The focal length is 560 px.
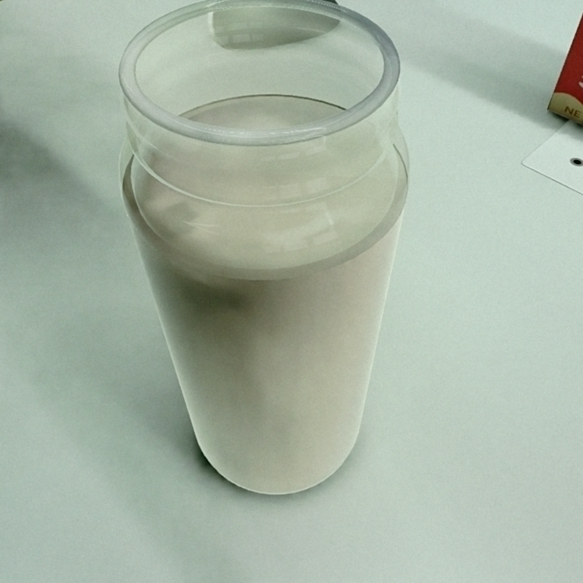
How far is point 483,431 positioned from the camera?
0.24 metres

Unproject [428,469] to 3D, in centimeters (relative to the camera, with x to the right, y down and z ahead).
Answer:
(5.6, 7.3, 23.1)

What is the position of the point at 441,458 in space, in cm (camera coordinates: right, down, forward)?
(6.2, 7.0, 23.4)

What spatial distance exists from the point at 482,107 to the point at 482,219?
116 millimetres

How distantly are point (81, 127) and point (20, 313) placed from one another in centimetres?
15.8

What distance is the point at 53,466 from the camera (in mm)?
232

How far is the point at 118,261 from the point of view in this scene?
0.998 feet

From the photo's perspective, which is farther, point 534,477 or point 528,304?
point 528,304

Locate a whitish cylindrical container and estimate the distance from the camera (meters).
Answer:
(266, 223), 0.112 meters

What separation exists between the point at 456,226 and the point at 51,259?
22.6cm

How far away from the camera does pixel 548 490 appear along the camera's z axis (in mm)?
225

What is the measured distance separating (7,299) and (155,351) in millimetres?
87

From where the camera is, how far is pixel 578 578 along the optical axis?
0.20 meters

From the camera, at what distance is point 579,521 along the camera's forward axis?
0.714 ft

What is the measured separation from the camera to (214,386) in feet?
0.52

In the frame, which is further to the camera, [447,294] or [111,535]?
[447,294]

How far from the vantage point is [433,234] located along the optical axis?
316 mm
